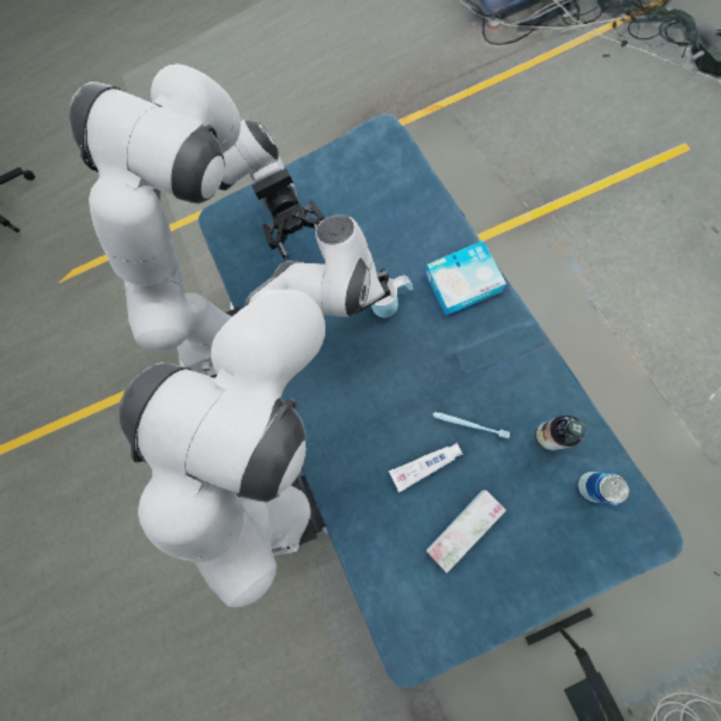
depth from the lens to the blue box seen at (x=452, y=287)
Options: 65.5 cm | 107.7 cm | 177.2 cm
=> 107.7 cm
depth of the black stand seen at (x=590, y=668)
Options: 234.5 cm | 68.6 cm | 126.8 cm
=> 126.8 cm
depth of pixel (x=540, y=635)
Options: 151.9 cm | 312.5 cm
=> 151.9 cm
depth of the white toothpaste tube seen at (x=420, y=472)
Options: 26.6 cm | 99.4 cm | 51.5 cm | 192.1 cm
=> 99.4 cm
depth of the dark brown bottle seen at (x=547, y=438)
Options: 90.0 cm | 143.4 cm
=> 90.0 cm
